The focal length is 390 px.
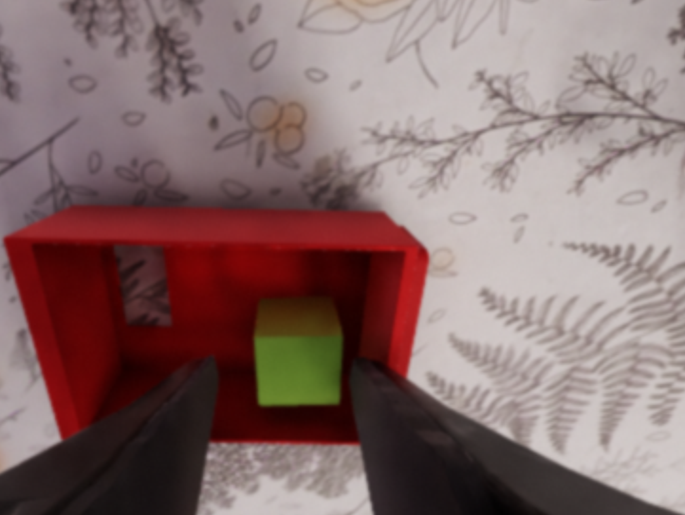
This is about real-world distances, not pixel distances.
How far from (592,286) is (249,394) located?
12.3 centimetres

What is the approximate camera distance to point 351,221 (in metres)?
0.111

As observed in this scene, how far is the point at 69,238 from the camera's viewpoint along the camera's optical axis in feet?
0.263

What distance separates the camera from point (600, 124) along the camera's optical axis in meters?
0.127

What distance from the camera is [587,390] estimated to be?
16.5 cm

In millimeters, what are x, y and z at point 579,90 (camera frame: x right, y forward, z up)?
(62, 123, 45)

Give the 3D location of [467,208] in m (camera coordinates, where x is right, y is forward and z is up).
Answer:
(0.036, 0.130, 0.015)

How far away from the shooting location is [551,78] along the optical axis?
0.394ft

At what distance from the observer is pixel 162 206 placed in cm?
11.3

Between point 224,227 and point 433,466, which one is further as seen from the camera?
point 224,227

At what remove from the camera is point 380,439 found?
0.085 m

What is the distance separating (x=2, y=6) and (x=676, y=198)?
0.199 meters

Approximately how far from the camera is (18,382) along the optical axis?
4.96 inches

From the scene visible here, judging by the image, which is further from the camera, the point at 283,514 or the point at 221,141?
the point at 283,514

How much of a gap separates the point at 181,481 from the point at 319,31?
11.3 cm

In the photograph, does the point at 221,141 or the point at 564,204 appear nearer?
the point at 221,141

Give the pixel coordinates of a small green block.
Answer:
(296, 346)

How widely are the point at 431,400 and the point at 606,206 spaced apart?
95 mm
